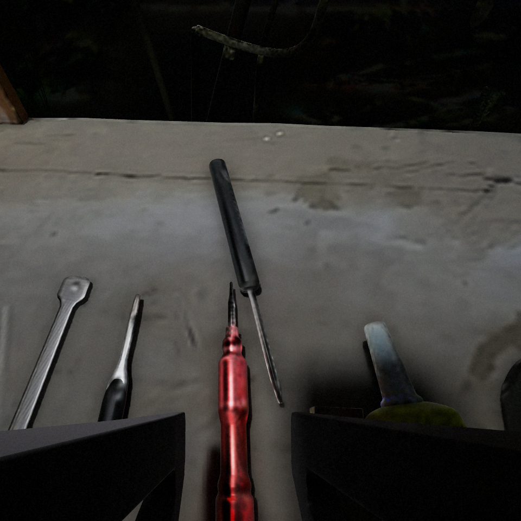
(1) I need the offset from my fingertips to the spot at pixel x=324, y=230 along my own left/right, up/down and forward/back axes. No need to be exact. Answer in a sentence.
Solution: The fingertips need to go 4 centimeters to the right, 6 centimeters up and 7 centimeters forward.
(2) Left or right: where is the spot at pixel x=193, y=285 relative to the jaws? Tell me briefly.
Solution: Left!
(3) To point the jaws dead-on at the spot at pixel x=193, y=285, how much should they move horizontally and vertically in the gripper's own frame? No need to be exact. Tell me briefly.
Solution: Move 2 centimeters to the left and 4 centimeters up.
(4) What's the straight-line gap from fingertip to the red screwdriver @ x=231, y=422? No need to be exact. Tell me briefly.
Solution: I estimate 2 centimeters.
